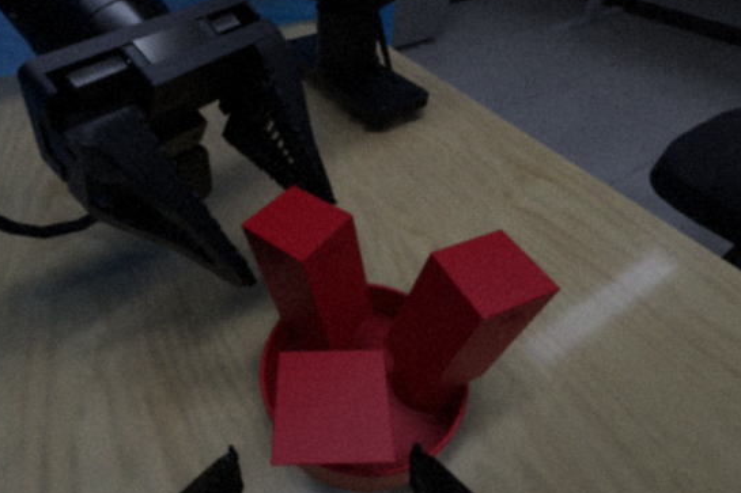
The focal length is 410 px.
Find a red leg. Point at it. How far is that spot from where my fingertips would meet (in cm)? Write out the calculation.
Where the fingertips would meet: at (327, 465), depth ≈ 13.2 cm
Red leg: at (346, 429), depth ≈ 11.9 cm
Forward = object depth − fingertip depth = 11.9 − 13.2 = -1.3 cm
Right of the fingertips ≈ 0.6 cm
Down from the fingertips ≈ -1.7 cm
Straight-line distance = √(forward² + right² + down²) = √((-1.3)² + 0.6² + (-1.7)²) = 2.2 cm
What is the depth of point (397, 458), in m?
0.194
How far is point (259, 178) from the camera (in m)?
0.346
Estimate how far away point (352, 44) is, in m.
0.395
